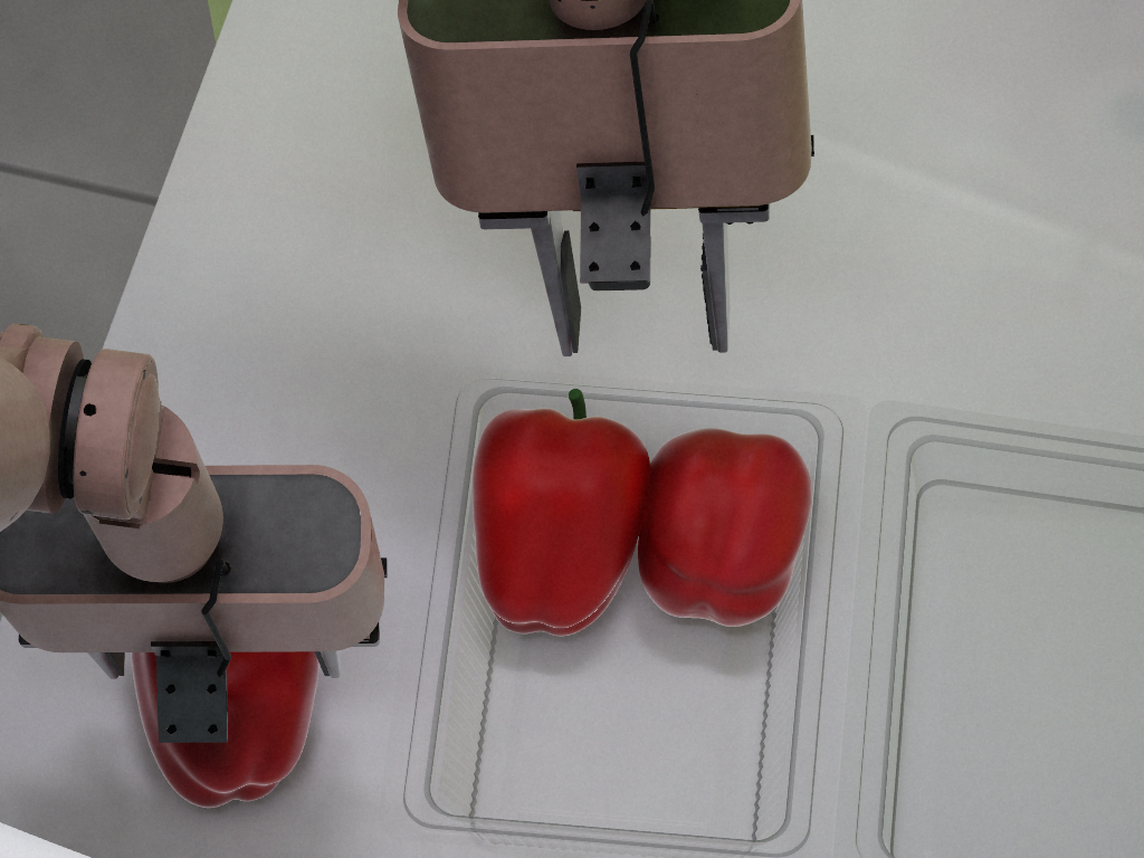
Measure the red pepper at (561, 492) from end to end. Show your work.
Physical size ≈ 9.8 cm
Opposite edges: (561, 413), (561, 635)
Apparent size = 635 - 413 = 222 px
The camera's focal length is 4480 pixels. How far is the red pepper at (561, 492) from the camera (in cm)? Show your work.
Distance = focal length × physical size / apparent size = 4480 × 9.8 / 222 = 197.8 cm
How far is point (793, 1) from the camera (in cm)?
167.0
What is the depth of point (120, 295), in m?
2.90
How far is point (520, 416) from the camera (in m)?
1.90
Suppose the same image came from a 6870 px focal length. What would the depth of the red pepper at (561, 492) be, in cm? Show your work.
Distance = focal length × physical size / apparent size = 6870 × 9.8 / 222 = 303.3 cm
